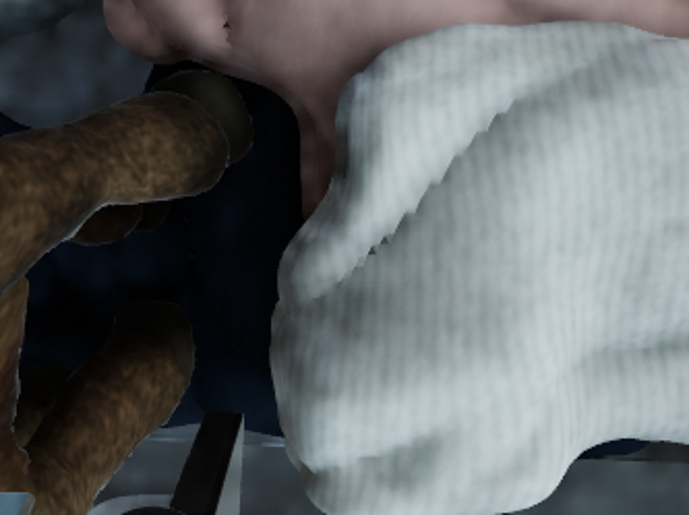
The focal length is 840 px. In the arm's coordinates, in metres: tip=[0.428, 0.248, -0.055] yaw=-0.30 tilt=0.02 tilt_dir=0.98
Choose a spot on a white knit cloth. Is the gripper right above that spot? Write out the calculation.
White knit cloth: pixel (493, 300)
Spot straight below the gripper: (449, 390)
Offset right in the picture ~ 0.011 m
Offset up in the picture ~ 0.020 m
Picture right, in the arm's axes = (cos(yaw), sin(yaw)) = (cos(-0.30), sin(-0.30)) = (0.955, -0.296)
Picture up, in the arm's axes = (-sin(yaw), cos(yaw)) = (0.296, 0.955)
Move = offset right * picture right + offset up * picture up = 0.011 * (0.955, -0.296) + 0.020 * (0.296, 0.955) = (0.016, 0.016) m
Target = tip + move = (0.428, 0.248) + (0.016, 0.016) = (0.444, 0.264) m
Length of the move = sqrt(0.016**2 + 0.016**2) = 0.023 m
Lined up (within 0.02 m)? 0.023 >= 0.02, so no
